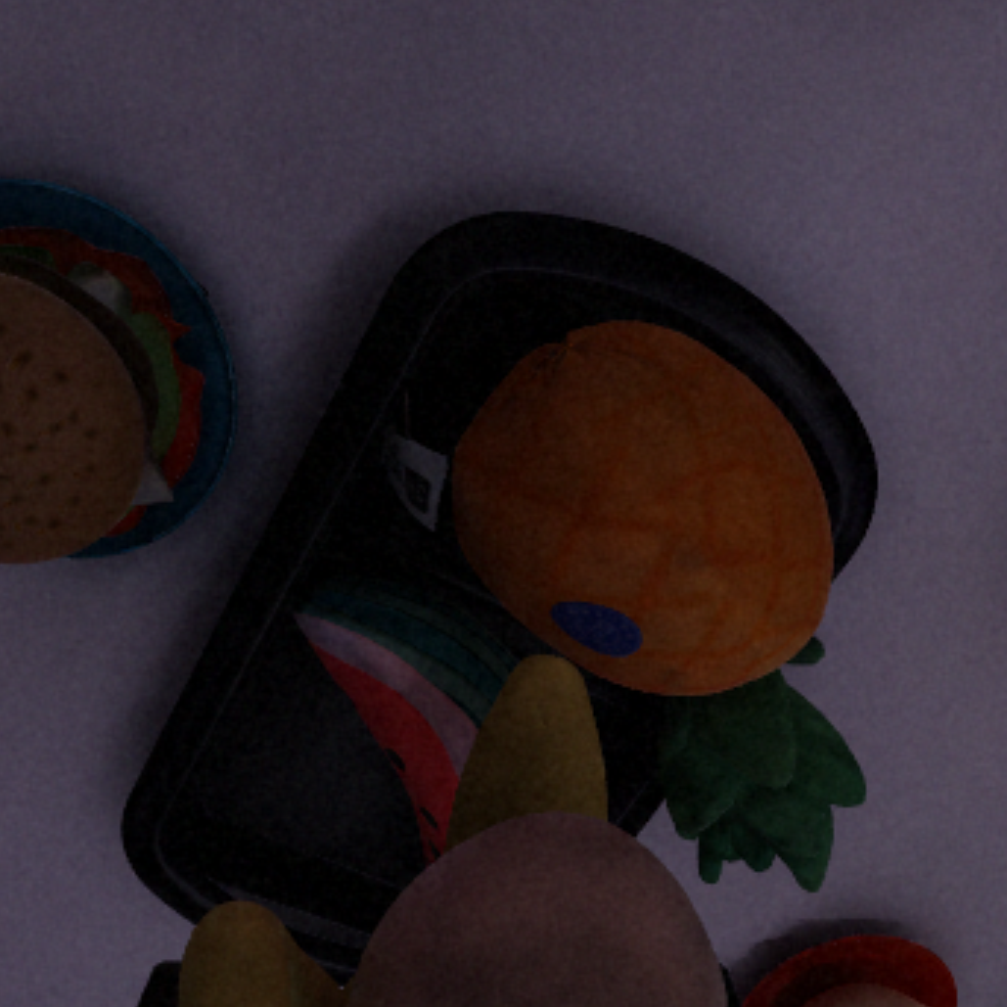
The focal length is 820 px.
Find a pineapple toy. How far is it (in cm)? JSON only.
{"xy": [717, 524], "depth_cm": 17.0}
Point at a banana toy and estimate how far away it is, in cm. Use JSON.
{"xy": [559, 979], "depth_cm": 7.0}
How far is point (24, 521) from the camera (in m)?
0.181
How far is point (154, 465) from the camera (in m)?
0.214
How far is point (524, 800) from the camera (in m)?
0.127
